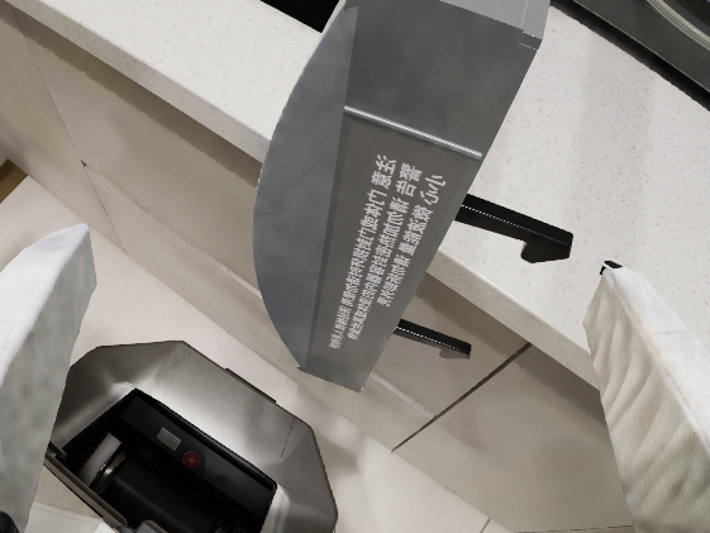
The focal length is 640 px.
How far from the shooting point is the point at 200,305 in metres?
1.07

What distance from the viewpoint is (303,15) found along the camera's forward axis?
46.8 centimetres

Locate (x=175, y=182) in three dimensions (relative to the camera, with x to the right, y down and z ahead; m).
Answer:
(-0.195, -0.091, 0.670)

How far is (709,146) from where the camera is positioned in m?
0.47

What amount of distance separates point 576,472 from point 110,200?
73.4 cm

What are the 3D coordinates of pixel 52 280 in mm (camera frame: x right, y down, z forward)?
(-48, 2, 94)

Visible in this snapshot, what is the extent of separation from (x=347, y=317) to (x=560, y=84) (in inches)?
13.04

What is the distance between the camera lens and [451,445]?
2.659 feet

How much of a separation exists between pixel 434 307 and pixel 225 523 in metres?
0.53

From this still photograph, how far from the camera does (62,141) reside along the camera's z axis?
825 mm

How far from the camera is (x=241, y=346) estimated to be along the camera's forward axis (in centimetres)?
119.6

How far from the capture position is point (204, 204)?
666 millimetres

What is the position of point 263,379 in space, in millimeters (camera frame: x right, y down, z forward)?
(-169, 212, 1176)

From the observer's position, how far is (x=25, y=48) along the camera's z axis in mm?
631

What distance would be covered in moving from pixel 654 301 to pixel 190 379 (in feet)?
2.79

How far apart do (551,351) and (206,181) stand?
368 mm

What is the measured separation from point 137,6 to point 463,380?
44.9cm

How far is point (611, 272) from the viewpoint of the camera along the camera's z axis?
0.380 feet
